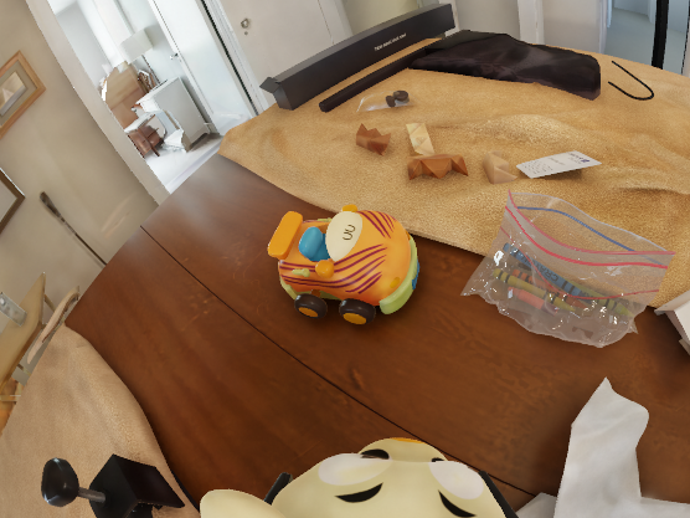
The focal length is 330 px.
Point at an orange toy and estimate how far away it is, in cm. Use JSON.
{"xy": [381, 255], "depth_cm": 24.3}
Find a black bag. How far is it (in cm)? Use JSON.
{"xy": [504, 63], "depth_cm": 45.1}
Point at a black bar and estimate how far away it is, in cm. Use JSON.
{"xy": [335, 101], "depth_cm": 52.9}
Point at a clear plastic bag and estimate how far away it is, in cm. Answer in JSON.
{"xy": [537, 247], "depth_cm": 19.8}
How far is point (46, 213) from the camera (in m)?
1.063
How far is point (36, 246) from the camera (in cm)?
105.3
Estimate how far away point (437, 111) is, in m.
0.447
